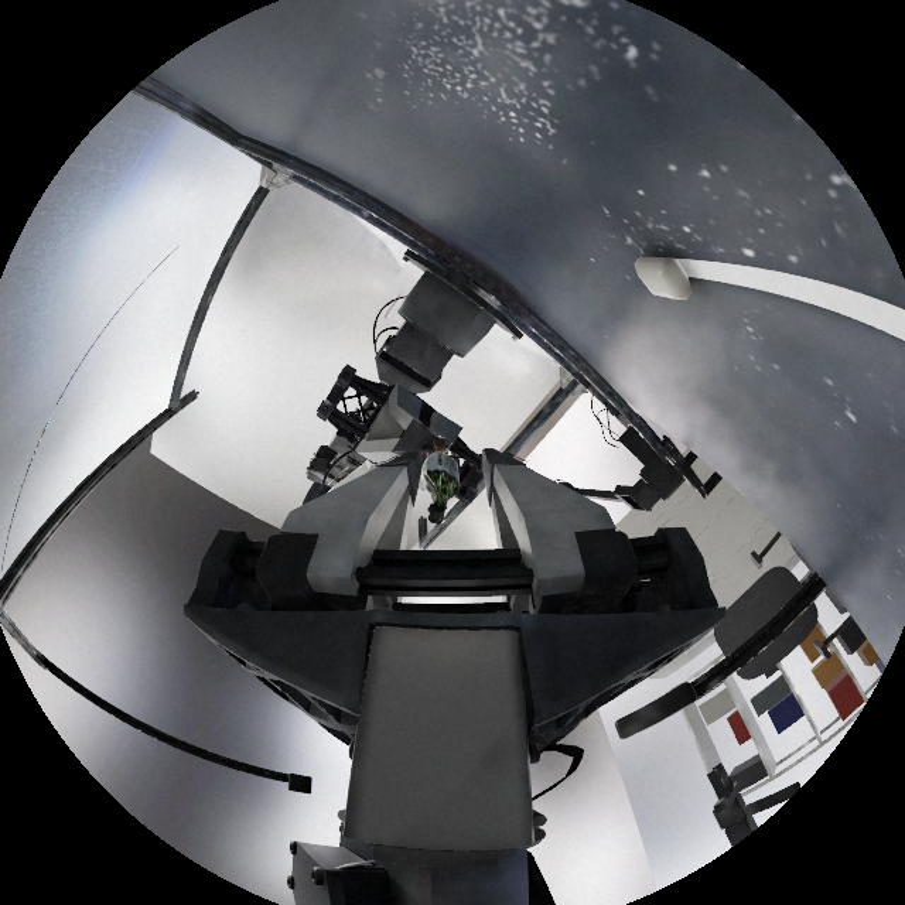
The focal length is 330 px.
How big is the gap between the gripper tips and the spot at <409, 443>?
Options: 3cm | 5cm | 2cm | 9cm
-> 5cm
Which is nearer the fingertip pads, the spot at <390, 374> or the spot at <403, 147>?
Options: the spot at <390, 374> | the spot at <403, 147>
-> the spot at <403, 147>
